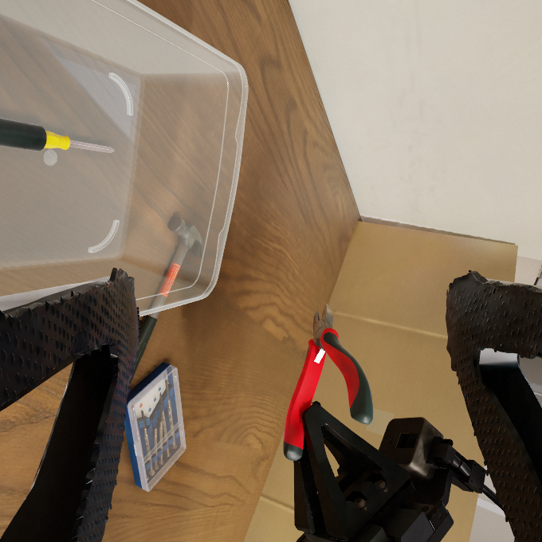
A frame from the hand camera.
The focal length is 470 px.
### From the camera, how far is the red handled pliers near (x=329, y=347), in centimetres? Answer in a sentence.
The red handled pliers near (x=329, y=347) has a depth from the camera of 32.4 cm.

### From the camera, how far is the point at (x=206, y=452), in centimetres? Answer in a sentence.
The point at (x=206, y=452) has a depth from the camera of 67.0 cm.

### From the camera, how far is the point at (x=486, y=346), in centimetres? Answer in a sentence.
The point at (x=486, y=346) has a depth from the camera of 7.6 cm.

### From the camera, how far is the point at (x=505, y=485), in centimetres? Answer in a sentence.
The point at (x=505, y=485) has a depth from the camera of 7.2 cm.

### From the camera, how far is the point at (x=484, y=200), in centimetres? Answer in a sentence.
The point at (x=484, y=200) has a depth from the camera of 84.0 cm.

### From the camera, how far is the point at (x=307, y=166), in centimetres? Answer in a sentence.
The point at (x=307, y=166) has a depth from the camera of 74.9 cm.

### Measure the straight-line distance from the point at (x=206, y=452) to the red handled pliers near (x=329, y=347). In centimetres, please. Answer in a sentence.
The 3D distance between the point at (x=206, y=452) and the red handled pliers near (x=329, y=347) comes to 42.1 cm.

